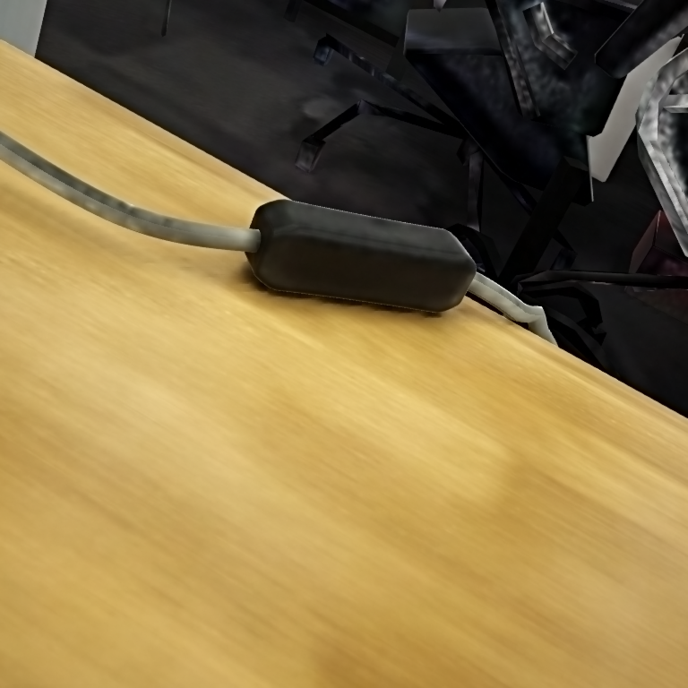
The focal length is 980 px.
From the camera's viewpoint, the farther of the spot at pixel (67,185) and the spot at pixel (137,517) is the spot at pixel (67,185).
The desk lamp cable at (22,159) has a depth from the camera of 9.2 in.
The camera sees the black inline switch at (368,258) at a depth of 10.0 in.
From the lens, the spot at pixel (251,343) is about 9.1 in away.
